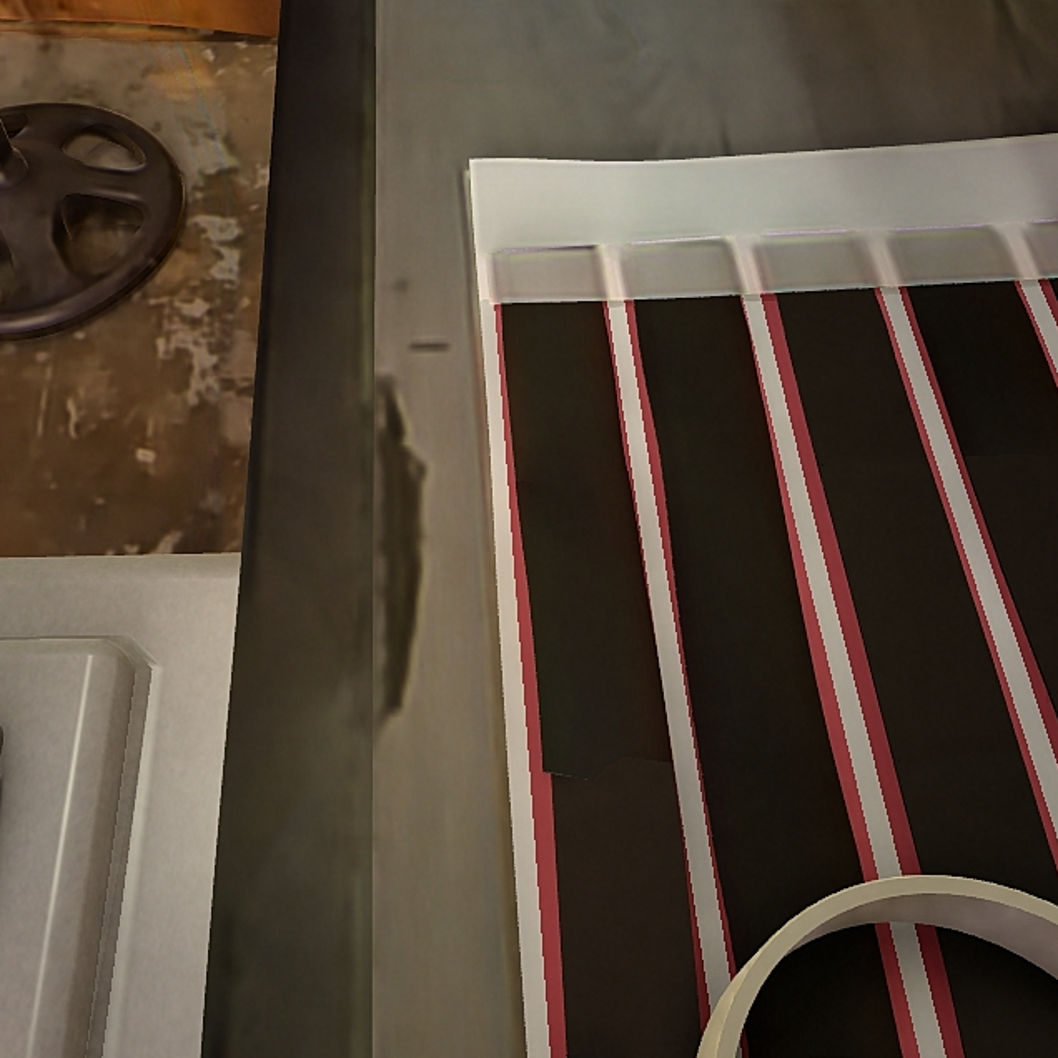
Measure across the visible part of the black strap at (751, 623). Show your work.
True span ≈ 2.7 cm
Opposite edges: (680, 637), (803, 614)
Span in the image = √((803 − 680)² + (637 − 614)²) = 125 px
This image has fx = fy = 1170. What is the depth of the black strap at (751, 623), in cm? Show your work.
Depth = focal length × true span / span in the image = 1170 × 2.7 / 125 = 25.3 cm
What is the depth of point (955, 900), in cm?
19.9
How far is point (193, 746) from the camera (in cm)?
78.4
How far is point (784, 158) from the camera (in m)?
0.329
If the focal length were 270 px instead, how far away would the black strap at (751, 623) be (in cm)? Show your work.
Depth = focal length × true span / span in the image = 270 × 2.7 / 125 = 5.8 cm
